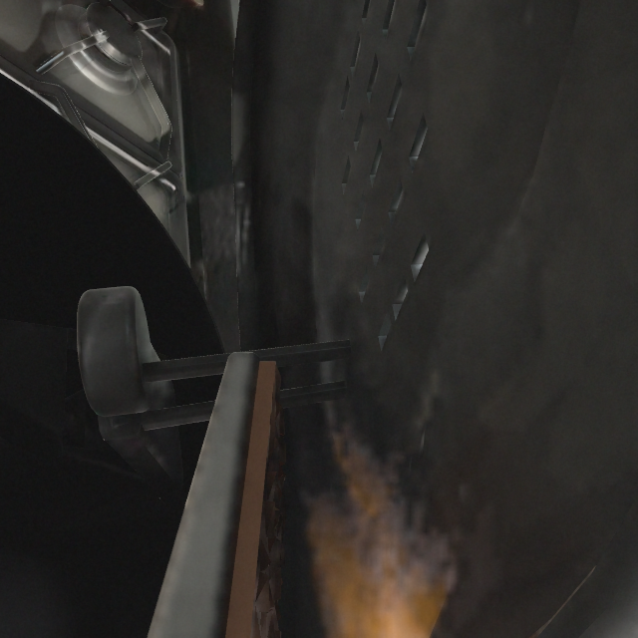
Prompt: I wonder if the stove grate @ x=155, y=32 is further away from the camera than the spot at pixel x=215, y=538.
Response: Yes.

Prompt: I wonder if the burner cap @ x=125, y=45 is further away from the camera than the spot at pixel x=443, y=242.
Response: Yes.

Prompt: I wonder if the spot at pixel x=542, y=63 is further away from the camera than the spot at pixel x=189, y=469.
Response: No.

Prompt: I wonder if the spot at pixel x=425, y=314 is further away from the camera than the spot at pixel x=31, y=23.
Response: No.

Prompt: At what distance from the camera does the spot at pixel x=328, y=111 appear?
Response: 16.2 cm.

